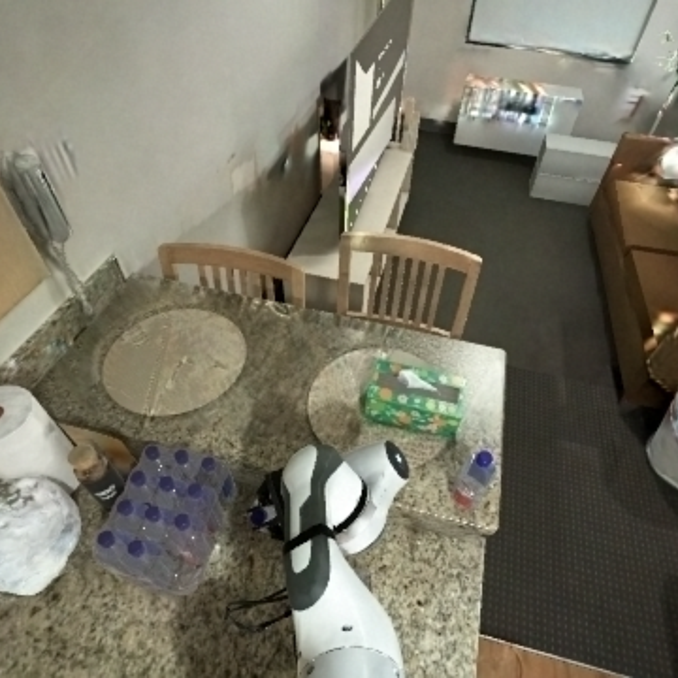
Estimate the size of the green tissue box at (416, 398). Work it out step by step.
Actual span ≈ 22.5 cm
Edges: (369, 388), (463, 408)
Span in pixels = √((463 − 369)² + (408 − 388)²) = 96 px
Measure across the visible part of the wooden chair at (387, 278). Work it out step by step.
Actual span ≈ 46.2 cm
Edges: (339, 268), (472, 296)
Span in pixels = √((472 − 339)² + (296 − 268)²) = 136 px
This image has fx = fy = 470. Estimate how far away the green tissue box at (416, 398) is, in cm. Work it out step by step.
Depth = focal length × actual span / span in pixels = 470 × 22.5 / 96 = 110.2 cm
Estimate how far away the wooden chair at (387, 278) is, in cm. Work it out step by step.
Depth = focal length × actual span / span in pixels = 470 × 46.2 / 136 = 159.7 cm
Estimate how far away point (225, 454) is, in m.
1.097
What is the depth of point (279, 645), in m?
0.949
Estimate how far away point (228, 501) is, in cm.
111.0
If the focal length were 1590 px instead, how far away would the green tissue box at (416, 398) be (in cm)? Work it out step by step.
Depth = focal length × actual span / span in pixels = 1590 × 22.5 / 96 = 372.7 cm
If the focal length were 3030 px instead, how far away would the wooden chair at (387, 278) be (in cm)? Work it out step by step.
Depth = focal length × actual span / span in pixels = 3030 × 46.2 / 136 = 1029.3 cm
